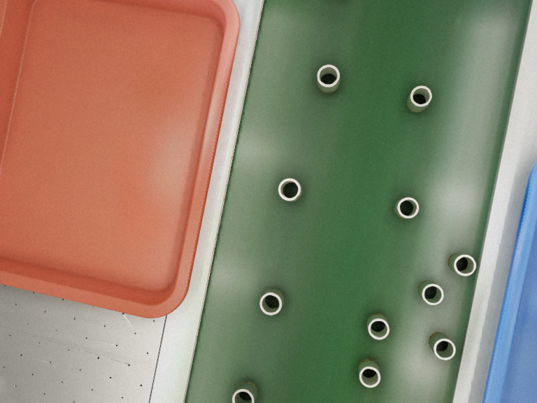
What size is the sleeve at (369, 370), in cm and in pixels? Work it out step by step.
Physical size ≈ 3.3 cm
Opposite edges: (369, 359), (369, 387)
Apparent size = 387 − 359 = 28 px
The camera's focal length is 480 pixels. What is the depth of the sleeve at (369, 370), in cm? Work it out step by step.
Depth = focal length × physical size / apparent size = 480 × 3.3 / 28 = 56.6 cm
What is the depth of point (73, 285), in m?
0.568
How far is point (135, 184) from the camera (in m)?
0.590
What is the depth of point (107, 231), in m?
0.593
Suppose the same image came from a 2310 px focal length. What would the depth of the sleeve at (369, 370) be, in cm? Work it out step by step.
Depth = focal length × physical size / apparent size = 2310 × 3.3 / 28 = 272.2 cm
